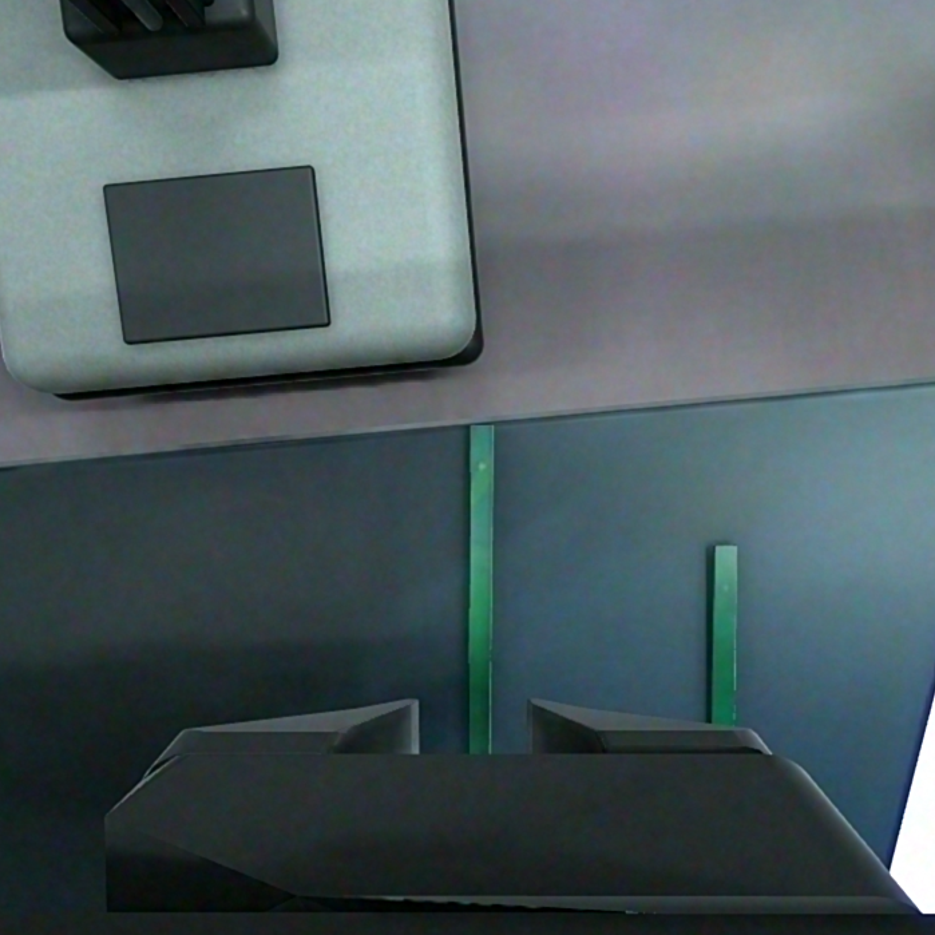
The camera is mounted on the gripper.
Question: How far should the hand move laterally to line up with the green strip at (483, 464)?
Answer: Right by 0.002 meters.

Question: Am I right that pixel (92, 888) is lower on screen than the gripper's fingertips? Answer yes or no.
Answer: Yes.

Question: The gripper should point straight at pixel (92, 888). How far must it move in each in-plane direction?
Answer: Left by 0.093 meters, down by 0.050 meters.

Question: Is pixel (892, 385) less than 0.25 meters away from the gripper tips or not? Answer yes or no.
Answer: Yes.

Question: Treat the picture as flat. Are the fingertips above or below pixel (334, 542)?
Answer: Below.

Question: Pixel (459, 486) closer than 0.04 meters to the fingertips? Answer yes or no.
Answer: No.

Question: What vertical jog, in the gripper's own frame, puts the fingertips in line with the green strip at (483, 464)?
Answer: Up by 0.054 meters.

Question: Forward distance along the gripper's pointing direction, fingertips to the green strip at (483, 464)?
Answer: 0.016 meters.

